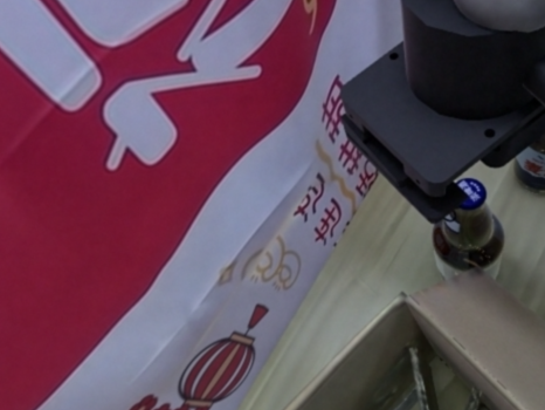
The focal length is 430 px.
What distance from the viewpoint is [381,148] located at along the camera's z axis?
0.643 feet

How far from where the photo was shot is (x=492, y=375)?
0.785ft

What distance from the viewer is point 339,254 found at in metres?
0.596

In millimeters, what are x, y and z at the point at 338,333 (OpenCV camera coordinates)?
(93, 162, 553)

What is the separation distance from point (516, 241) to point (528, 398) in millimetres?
327

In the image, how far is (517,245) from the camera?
50.7 centimetres

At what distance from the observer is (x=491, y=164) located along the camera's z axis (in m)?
0.177

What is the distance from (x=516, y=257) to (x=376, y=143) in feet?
1.335

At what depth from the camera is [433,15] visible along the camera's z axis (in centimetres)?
13.3

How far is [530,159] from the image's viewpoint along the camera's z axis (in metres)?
0.465

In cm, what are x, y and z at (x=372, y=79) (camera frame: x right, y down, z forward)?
(4.7, -5.6, 18.6)

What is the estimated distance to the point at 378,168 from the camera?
200 millimetres

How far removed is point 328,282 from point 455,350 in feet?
1.093

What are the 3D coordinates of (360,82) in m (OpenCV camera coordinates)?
(0.042, -0.055, 0.188)

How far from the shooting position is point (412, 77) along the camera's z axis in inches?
6.62
